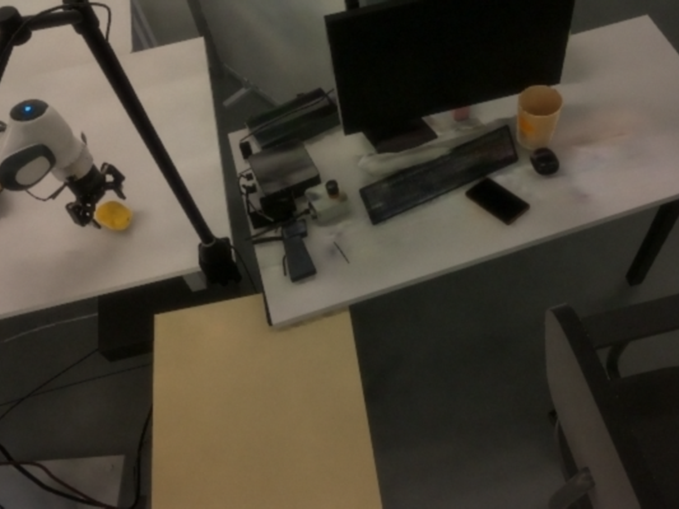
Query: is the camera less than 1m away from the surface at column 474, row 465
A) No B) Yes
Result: A
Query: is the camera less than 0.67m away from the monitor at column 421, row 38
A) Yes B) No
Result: B
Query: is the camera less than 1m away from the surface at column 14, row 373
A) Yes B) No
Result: B
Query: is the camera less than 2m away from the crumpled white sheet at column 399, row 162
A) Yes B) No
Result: A
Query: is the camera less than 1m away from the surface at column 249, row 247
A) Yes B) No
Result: B
